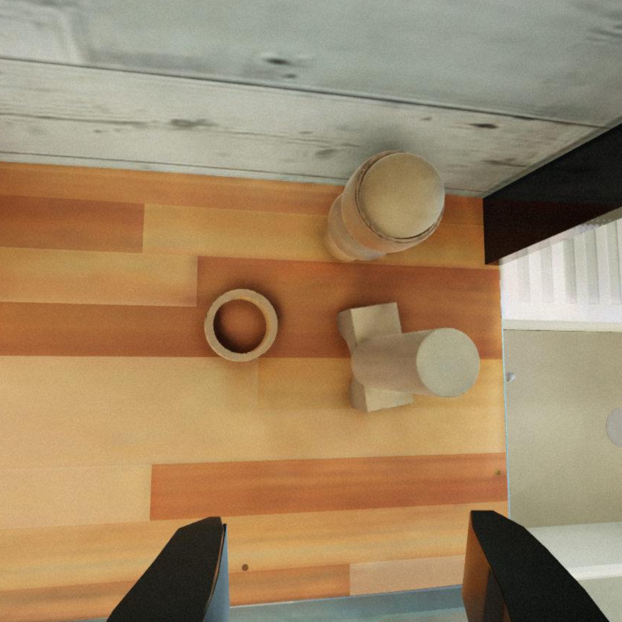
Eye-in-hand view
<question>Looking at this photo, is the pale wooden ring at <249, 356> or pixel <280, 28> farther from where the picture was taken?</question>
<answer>pale wooden ring at <249, 356></answer>
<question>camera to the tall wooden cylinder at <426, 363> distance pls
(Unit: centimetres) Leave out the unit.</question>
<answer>23.8</answer>
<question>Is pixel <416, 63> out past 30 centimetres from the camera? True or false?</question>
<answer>False</answer>
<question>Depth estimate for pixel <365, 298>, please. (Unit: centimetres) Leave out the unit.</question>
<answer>36.4</answer>
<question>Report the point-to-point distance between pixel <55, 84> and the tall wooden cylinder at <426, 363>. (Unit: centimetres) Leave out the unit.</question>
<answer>19.0</answer>
